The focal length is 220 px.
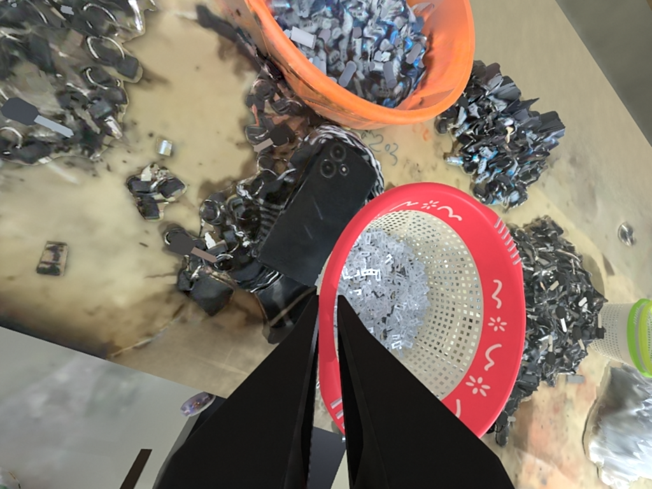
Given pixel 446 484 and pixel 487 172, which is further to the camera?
pixel 487 172

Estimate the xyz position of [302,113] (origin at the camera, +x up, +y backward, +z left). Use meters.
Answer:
(0.173, -0.286, 0.032)

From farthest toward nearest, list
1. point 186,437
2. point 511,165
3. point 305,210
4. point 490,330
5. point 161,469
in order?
1. point 161,469
2. point 186,437
3. point 511,165
4. point 305,210
5. point 490,330

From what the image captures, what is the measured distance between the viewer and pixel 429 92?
0.328 m

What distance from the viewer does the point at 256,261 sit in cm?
23.4

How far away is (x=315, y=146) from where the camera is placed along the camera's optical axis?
0.250 metres

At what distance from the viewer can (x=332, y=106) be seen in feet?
0.841

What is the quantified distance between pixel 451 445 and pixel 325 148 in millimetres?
251

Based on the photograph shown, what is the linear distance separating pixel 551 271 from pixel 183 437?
1168mm

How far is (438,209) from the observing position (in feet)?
0.486

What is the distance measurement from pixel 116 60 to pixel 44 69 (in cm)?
5.7

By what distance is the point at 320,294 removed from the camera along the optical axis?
0.102 metres

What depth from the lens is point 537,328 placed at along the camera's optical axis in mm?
360

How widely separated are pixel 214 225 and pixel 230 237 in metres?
0.022

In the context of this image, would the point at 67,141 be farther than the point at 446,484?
Yes

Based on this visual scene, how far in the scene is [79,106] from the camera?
0.676 feet

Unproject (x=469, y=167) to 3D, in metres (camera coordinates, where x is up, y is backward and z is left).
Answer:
(0.140, -0.391, -0.259)
